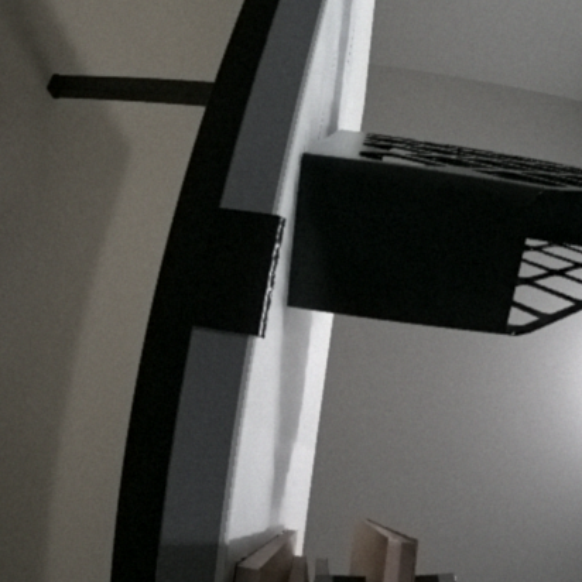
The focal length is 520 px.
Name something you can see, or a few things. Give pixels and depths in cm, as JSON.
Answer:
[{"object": "black book holder", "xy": [404, 257], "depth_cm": 22.2}]

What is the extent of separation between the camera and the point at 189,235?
0.253 meters

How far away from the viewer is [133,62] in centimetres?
146.7

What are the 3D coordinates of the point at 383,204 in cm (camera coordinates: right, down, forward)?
(3.9, -3.7, 21.6)

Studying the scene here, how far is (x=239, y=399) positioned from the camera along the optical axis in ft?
0.572

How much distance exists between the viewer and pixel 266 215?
0.190 metres

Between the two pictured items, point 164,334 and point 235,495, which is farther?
point 164,334

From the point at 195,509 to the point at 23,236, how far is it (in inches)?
44.80

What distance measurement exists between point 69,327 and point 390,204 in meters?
1.366

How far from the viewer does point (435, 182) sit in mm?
209

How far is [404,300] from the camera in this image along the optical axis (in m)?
0.229

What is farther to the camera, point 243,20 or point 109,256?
point 109,256

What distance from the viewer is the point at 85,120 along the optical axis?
1.284 meters

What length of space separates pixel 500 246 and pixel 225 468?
146mm

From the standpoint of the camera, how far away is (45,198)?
117.9 cm

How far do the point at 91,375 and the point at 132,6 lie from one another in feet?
3.701

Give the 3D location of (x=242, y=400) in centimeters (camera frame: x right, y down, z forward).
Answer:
(-1.7, 3.7, 17.4)
